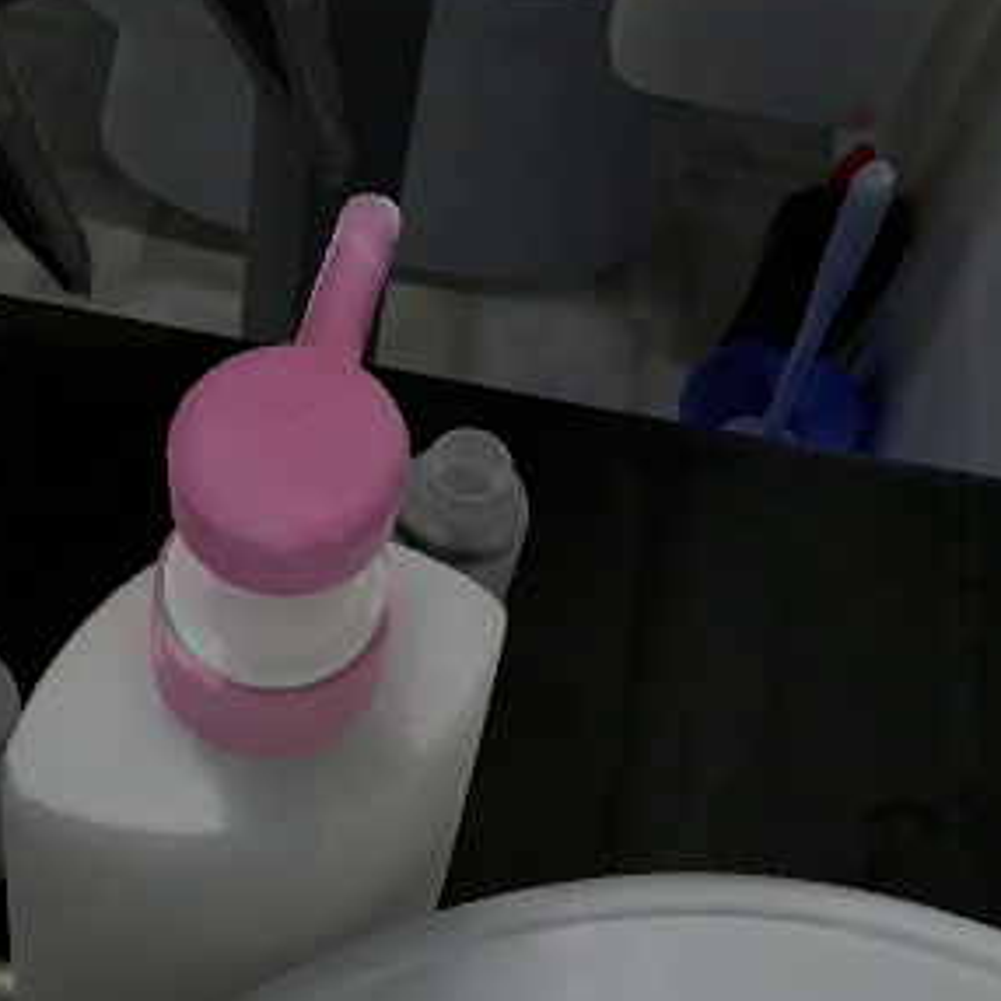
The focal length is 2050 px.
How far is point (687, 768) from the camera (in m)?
0.519
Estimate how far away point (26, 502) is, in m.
0.545
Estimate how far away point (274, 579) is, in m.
0.266
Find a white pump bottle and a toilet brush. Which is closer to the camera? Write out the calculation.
White pump bottle: at (264, 785), depth ≈ 30.6 cm
Toilet brush: at (841, 271), depth ≈ 120.1 cm
Comparison: 30.6 < 120.1
Answer: white pump bottle
